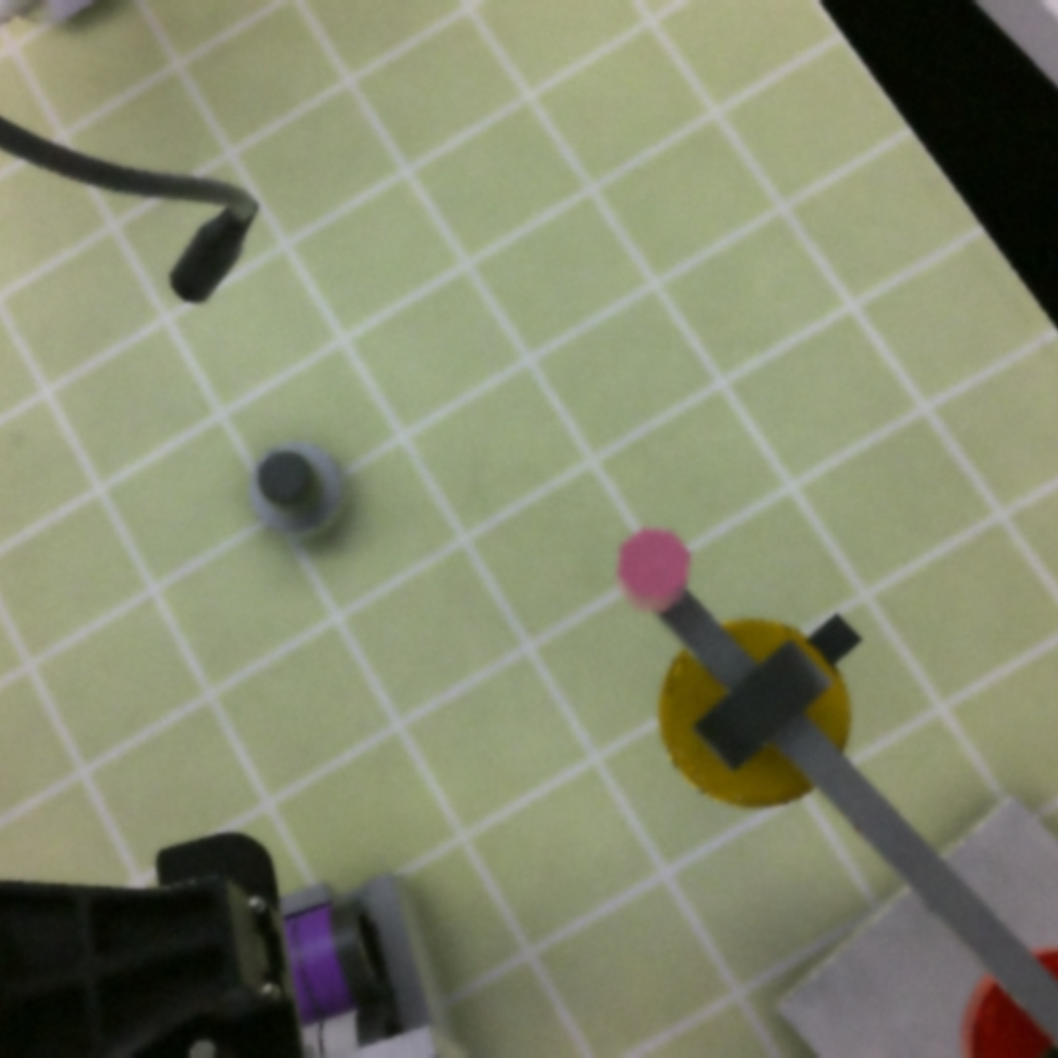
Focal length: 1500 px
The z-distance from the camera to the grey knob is 18.2 inches.
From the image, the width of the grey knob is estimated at 1.2 inches.
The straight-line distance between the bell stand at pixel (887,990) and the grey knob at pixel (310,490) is 8.7 inches.
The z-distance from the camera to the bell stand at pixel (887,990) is 16.5 inches.
